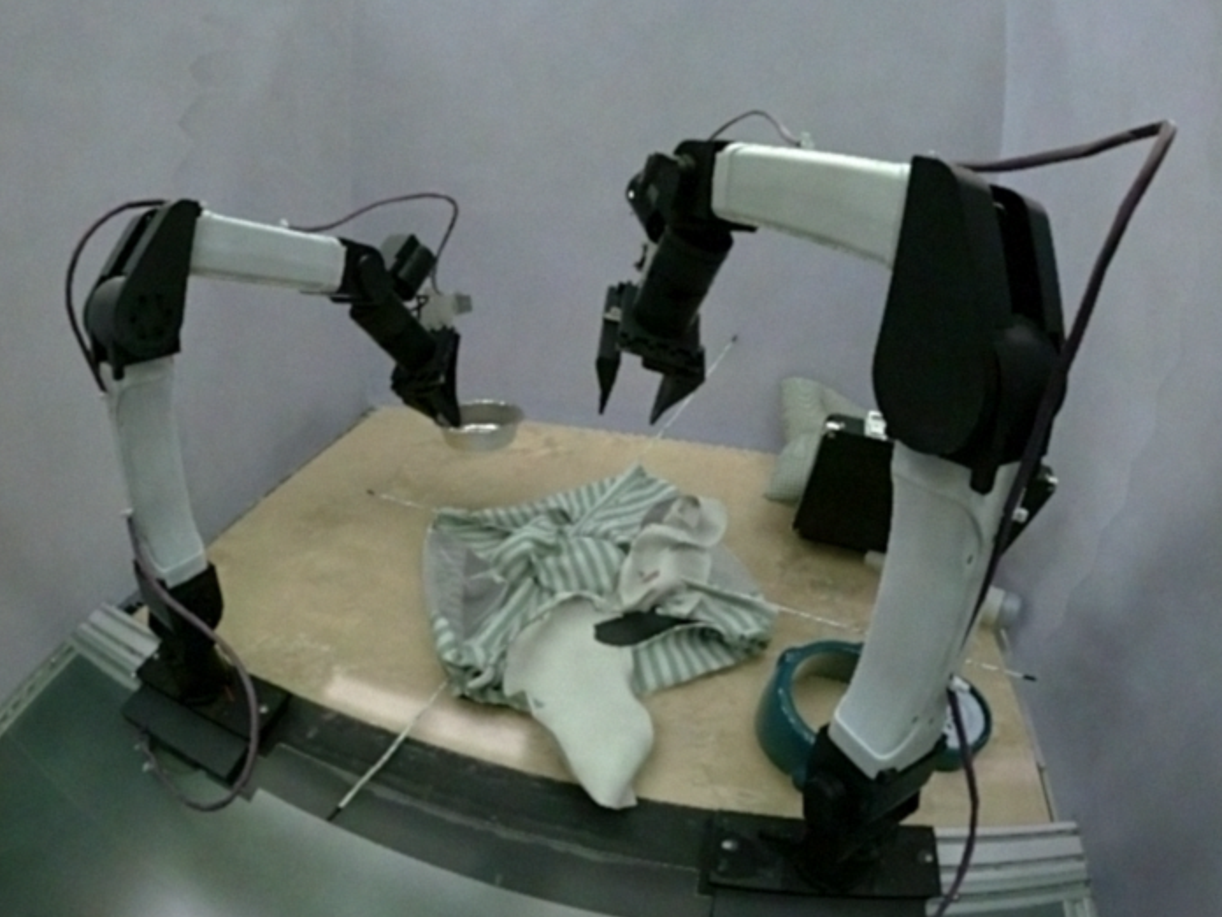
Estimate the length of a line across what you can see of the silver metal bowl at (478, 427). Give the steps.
Physical span ≈ 9.8 cm
Edges: (437, 426), (517, 426)
Span in pixels = 517 - 437 = 80 px
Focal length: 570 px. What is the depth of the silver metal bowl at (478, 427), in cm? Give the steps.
Distance from the camera = focal length · physical span / span in pixels = 570 · 9.8 / 80 = 69.8 cm
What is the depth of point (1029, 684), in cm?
52.0
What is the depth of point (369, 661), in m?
0.564
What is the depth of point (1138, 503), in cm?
37.2
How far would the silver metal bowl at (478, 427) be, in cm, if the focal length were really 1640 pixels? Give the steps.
Distance from the camera = focal length · physical span / span in pixels = 1640 · 9.8 / 80 = 200.9 cm
